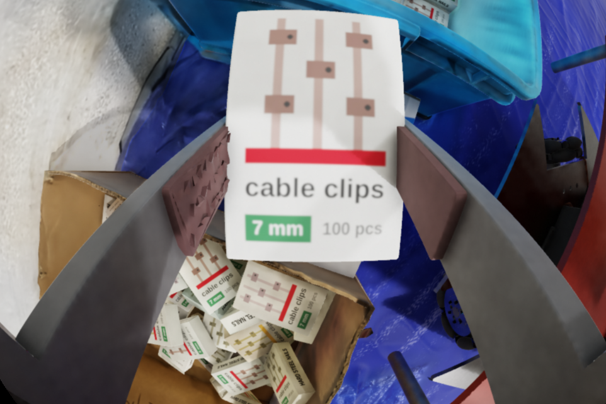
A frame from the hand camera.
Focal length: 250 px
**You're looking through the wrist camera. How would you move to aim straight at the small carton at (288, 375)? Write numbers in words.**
thirty-three millimetres left, three hundred eleven millimetres down

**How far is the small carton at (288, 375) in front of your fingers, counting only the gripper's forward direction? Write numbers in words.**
eleven millimetres

